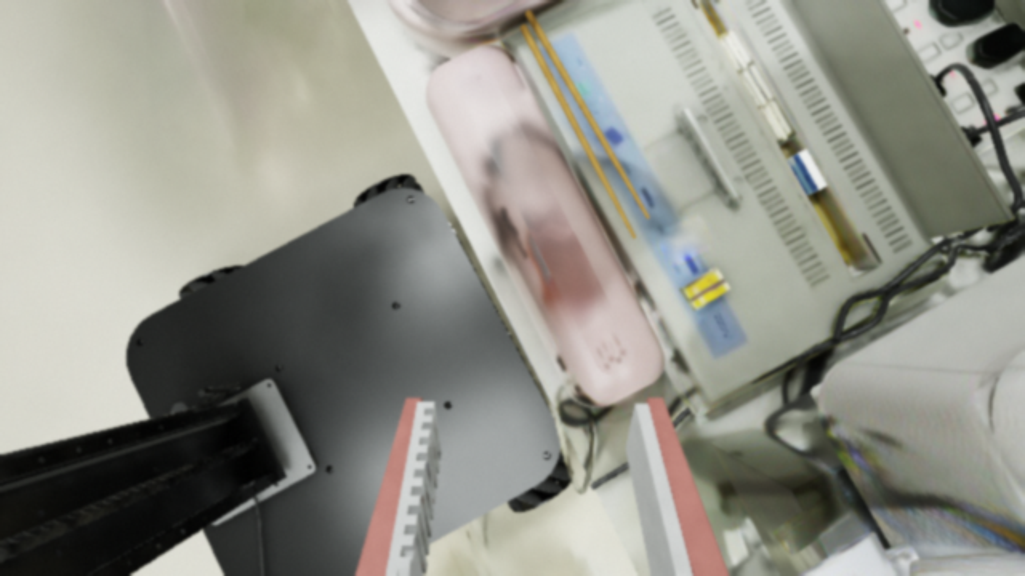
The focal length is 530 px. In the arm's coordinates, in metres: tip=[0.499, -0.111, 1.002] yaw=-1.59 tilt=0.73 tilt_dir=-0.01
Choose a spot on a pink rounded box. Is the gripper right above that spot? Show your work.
Pink rounded box: pixel (497, 175)
Going straight down, the gripper lands at: (518, 341)
Offset right in the image ~ -0.022 m
Offset up in the image ~ 0.158 m
Image right, in the arm's axes = (cos(yaw), sin(yaw)) = (cos(-1.59), sin(-1.59)) = (-0.019, -1.000)
Image up, in the arm's axes = (-sin(yaw), cos(yaw)) = (1.000, -0.019)
Move = offset right * image right + offset up * image up = -0.022 * (-0.019, -1.000) + 0.158 * (1.000, -0.019) = (0.158, 0.019) m
Goal = tip + move = (0.499, -0.111) + (0.158, 0.019) = (0.657, -0.092) m
Distance to move = sqrt(0.158**2 + 0.019**2) = 0.159 m
Lined up (within 0.02 m)? 0.159 >= 0.02, so no
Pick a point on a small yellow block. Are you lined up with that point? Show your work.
Small yellow block: pixel (703, 295)
Going straight down, the gripper lands at: (518, 341)
Offset right in the image ~ 0.153 m
Offset up in the image ~ 0.055 m
Image right, in the arm's axes = (cos(yaw), sin(yaw)) = (cos(-1.59), sin(-1.59)) = (-0.019, -1.000)
Image up, in the arm's axes = (-sin(yaw), cos(yaw)) = (1.000, -0.019)
Move = offset right * image right + offset up * image up = 0.153 * (-0.019, -1.000) + 0.055 * (1.000, -0.019) = (0.052, -0.154) m
Goal = tip + move = (0.499, -0.111) + (0.052, -0.154) = (0.551, -0.265) m
Distance to move = sqrt(0.052**2 + (-0.154)**2) = 0.163 m
Lined up (within 0.02 m)? 0.163 >= 0.02, so no
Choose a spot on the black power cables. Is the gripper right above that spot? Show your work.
Black power cables: pixel (836, 330)
Going straight down, the gripper lands at: (518, 341)
Offset right in the image ~ 0.263 m
Offset up in the image ~ 0.025 m
Image right, in the arm's axes = (cos(yaw), sin(yaw)) = (cos(-1.59), sin(-1.59)) = (-0.019, -1.000)
Image up, in the arm's axes = (-sin(yaw), cos(yaw)) = (1.000, -0.019)
Move = offset right * image right + offset up * image up = 0.263 * (-0.019, -1.000) + 0.025 * (1.000, -0.019) = (0.020, -0.263) m
Goal = tip + move = (0.499, -0.111) + (0.020, -0.263) = (0.519, -0.374) m
Distance to move = sqrt(0.020**2 + (-0.263)**2) = 0.264 m
Lined up (within 0.02 m)? 0.264 >= 0.02, so no
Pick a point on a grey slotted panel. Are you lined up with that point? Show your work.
Grey slotted panel: pixel (750, 231)
Going straight down, the gripper lands at: (518, 341)
Offset right in the image ~ 0.199 m
Offset up in the image ~ 0.111 m
Image right, in the arm's axes = (cos(yaw), sin(yaw)) = (cos(-1.59), sin(-1.59)) = (-0.019, -1.000)
Image up, in the arm's axes = (-sin(yaw), cos(yaw)) = (1.000, -0.019)
Move = offset right * image right + offset up * image up = 0.199 * (-0.019, -1.000) + 0.111 * (1.000, -0.019) = (0.107, -0.201) m
Goal = tip + move = (0.499, -0.111) + (0.107, -0.201) = (0.606, -0.312) m
Distance to move = sqrt(0.107**2 + (-0.201)**2) = 0.228 m
Lined up (within 0.02 m)? 0.228 >= 0.02, so no
